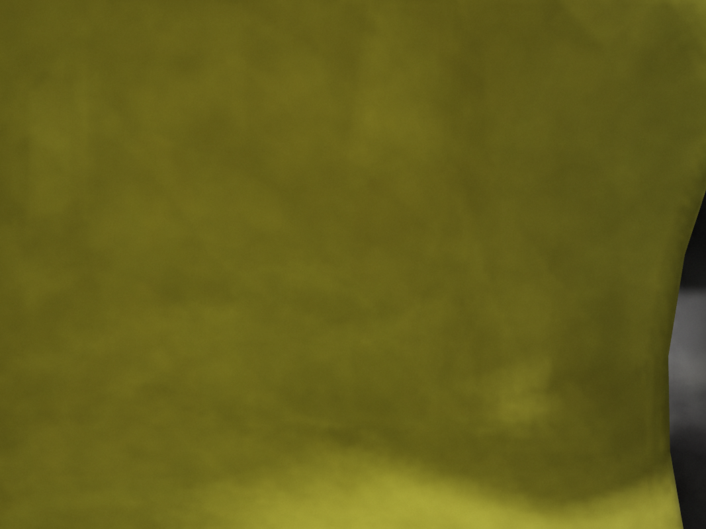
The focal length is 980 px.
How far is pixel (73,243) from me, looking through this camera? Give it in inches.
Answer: 2.9 inches
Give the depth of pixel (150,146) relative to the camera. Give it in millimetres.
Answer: 72 millimetres
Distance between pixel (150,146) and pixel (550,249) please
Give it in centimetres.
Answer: 3.0 centimetres
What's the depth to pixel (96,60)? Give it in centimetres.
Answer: 7.0 centimetres
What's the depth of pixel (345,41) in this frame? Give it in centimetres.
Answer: 6.8 centimetres
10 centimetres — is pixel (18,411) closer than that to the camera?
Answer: Yes
